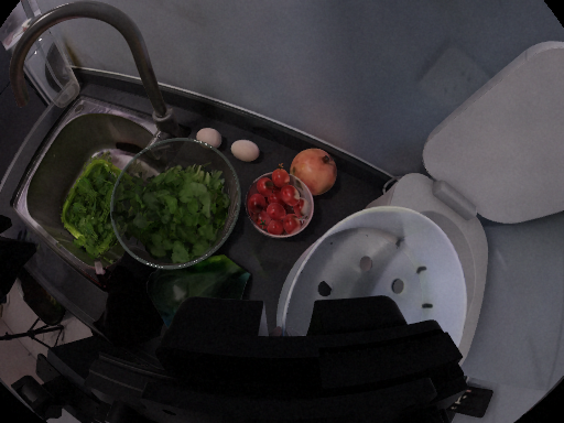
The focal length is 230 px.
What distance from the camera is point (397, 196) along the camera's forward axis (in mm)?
308

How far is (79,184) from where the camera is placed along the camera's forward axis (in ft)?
1.506

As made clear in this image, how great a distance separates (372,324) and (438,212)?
1.200 ft

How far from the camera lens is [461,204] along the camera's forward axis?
0.305m

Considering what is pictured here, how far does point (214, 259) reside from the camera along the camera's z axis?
0.363 m

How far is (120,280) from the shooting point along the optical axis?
1.105 ft

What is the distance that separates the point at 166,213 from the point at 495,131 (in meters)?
0.442

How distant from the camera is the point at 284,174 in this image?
1.222 feet

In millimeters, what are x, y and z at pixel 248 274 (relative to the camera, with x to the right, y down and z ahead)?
(-57, 107, 378)

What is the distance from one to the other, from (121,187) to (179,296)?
0.186 m

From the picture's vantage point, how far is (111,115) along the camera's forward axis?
469mm

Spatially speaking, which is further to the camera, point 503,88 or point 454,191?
point 454,191

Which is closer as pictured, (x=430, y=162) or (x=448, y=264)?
(x=448, y=264)

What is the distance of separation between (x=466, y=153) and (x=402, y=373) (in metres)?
0.326

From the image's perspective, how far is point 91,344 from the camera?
1.309 feet

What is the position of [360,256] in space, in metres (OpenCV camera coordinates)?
(0.081, 0.046, 0.227)

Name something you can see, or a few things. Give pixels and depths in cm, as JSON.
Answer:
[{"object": "black tripod stand", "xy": [61, 327], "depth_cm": 80.2}, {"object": "greens", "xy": [183, 224], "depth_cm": 31.9}, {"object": "steel tap spout", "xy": [117, 15], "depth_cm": 15.6}]

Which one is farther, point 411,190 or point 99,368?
point 411,190
